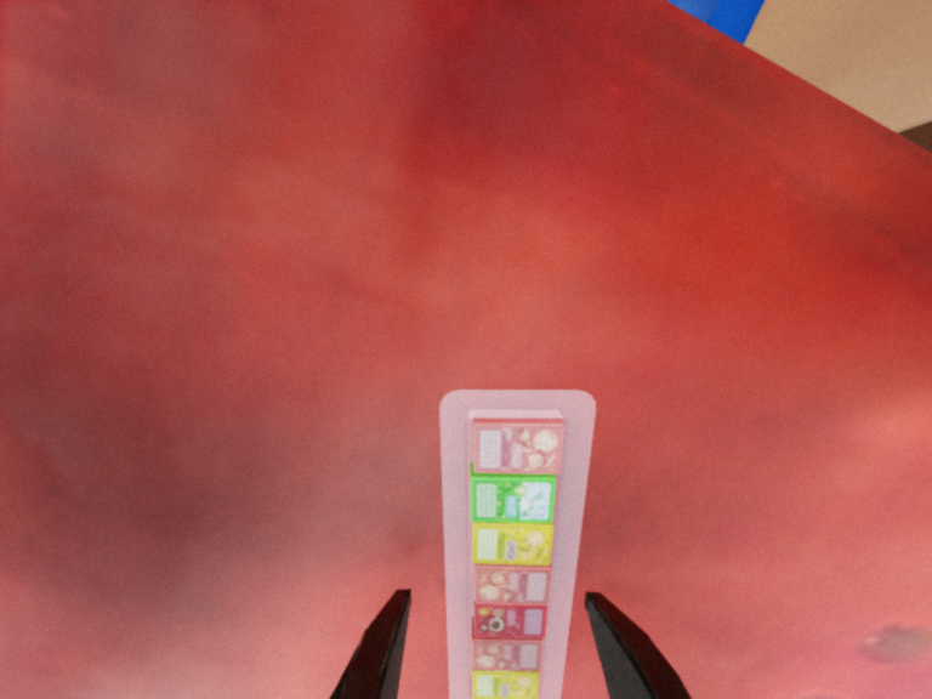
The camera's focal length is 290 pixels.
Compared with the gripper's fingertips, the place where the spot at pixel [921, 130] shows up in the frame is higher.
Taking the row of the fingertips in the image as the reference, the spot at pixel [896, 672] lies below it.
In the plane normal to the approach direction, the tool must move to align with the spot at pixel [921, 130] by 13.5 cm to the right and 14.8 cm up.
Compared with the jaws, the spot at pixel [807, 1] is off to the right.
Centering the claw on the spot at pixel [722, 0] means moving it 14.6 cm to the right and 27.0 cm up.
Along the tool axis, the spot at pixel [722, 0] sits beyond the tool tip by 13.6 cm.
